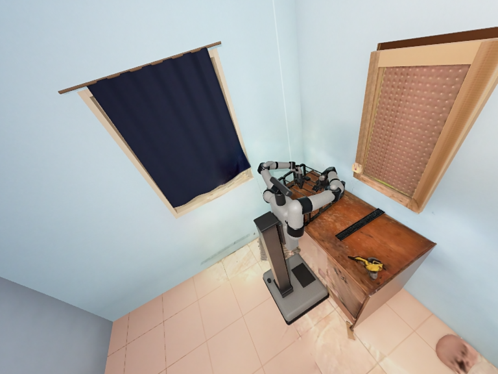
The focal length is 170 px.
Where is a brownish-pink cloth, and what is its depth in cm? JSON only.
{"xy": [449, 353], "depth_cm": 124.4}
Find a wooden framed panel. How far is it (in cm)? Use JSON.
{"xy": [422, 106], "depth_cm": 88.2}
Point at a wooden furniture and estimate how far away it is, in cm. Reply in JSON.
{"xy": [346, 279], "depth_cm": 122.3}
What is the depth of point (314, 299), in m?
1.582
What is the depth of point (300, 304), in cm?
157.0
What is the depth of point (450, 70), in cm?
74.4
